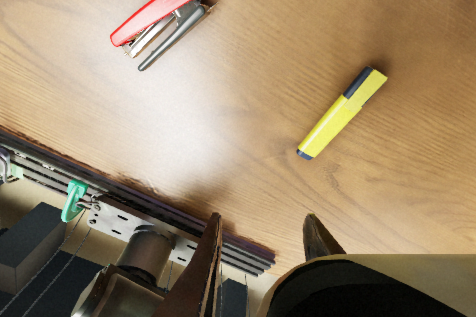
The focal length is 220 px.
How much reach is still needed along the approach axis to get level with the spot at (143, 246)?
Answer:
~7.5 centimetres
How much reach is still needed along the approach axis to get level with the spot at (260, 97)?
Answer:
~15.6 centimetres
Work out how far left or right the spot at (143, 246) is from the claw.
Answer:
left 13.9 centimetres
